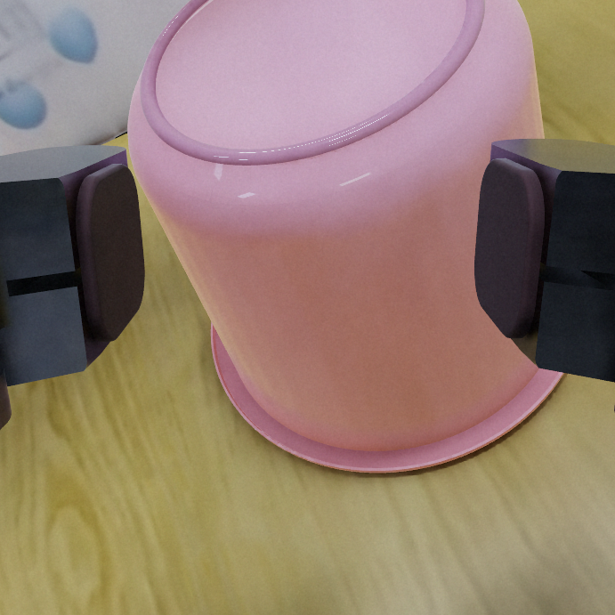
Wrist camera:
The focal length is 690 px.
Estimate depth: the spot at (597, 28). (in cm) 47
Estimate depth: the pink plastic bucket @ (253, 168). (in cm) 23
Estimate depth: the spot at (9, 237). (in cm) 10
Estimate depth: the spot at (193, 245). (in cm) 26
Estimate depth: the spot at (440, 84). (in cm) 22
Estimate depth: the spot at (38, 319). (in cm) 11
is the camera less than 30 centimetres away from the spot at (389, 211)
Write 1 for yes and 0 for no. 1
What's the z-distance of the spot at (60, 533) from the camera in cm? 37
